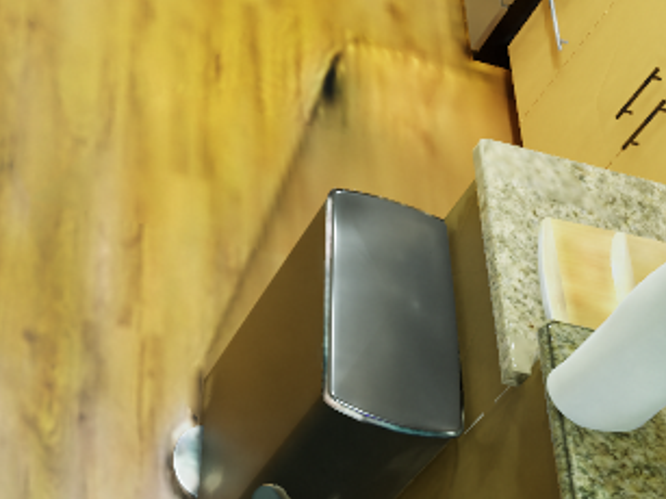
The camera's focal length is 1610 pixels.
**Work out how far the spot at (452,367) is from the camera's viewpoint. (in meters) Roughly is fine. Answer in a sentence.**
The spot at (452,367) lies at roughly 2.8 meters from the camera.

**Work out how far the spot at (636,142) is from the camera's viewpoint. (in meters) Roughly is fine. Answer in a sentence.**
The spot at (636,142) lies at roughly 3.5 meters from the camera.

**Work out how far the spot at (304,452) is from the camera's viewpoint. (in meters) Roughly is fine. Answer in a sentence.**
The spot at (304,452) lies at roughly 2.7 meters from the camera.

**Work out how far the spot at (361,404) is from the camera's viewpoint. (in meters) Roughly is fine. Answer in a sentence.**
The spot at (361,404) lies at roughly 2.6 meters from the camera.

**Work out how far the spot at (571,263) is from the camera's viewpoint. (in meters) Roughly is fine. Answer in a sentence.**
The spot at (571,263) lies at roughly 2.7 meters from the camera.

